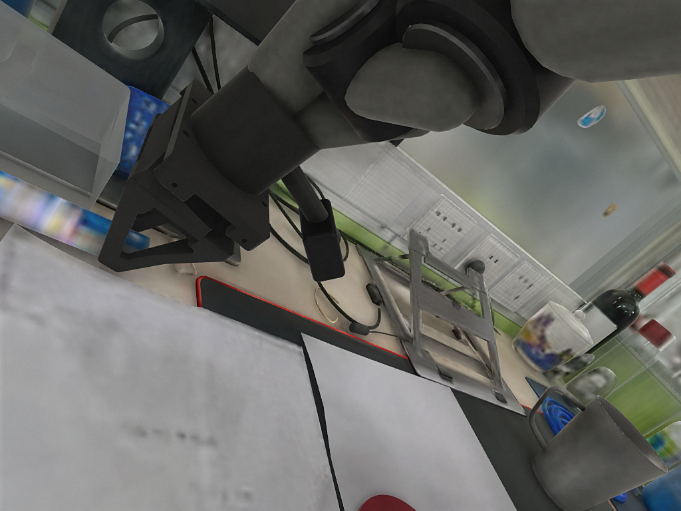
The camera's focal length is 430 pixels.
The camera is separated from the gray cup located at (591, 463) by 42 centimeters.
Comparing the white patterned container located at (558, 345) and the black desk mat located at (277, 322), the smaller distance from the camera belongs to the black desk mat.
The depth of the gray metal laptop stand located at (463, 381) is 52 centimeters.
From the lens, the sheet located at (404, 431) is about 35 centimeters away.
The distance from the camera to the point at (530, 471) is 46 centimeters.
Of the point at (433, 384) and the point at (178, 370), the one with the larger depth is the point at (433, 384).
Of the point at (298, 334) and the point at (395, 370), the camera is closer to the point at (298, 334).
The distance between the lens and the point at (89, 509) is 17 centimeters.
